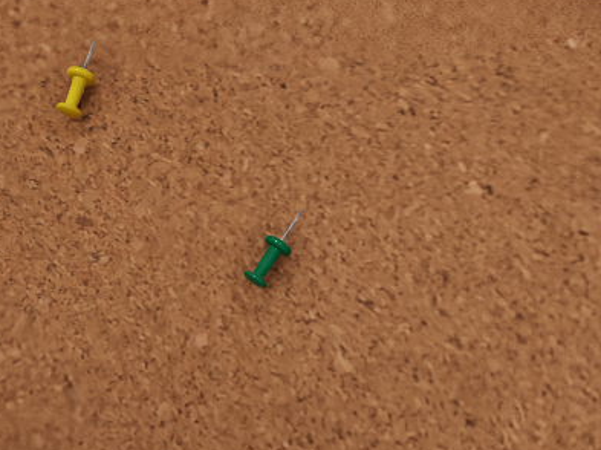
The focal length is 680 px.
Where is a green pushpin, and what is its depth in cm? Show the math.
Position in the image: (265, 267)
Opposite edges: (250, 281), (301, 215)
Size in pixels = √((301 - 250)² + (281 - 215)²) = 83 px
Actual size ≈ 2.3 cm
Depth = focal length × actual size / size in pixels = 680 × 2.3 / 83 = 18.8 cm
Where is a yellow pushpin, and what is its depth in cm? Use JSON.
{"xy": [75, 91], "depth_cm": 18.6}
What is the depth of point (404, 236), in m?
0.185
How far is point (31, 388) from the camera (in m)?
0.167
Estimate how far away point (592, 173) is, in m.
0.194
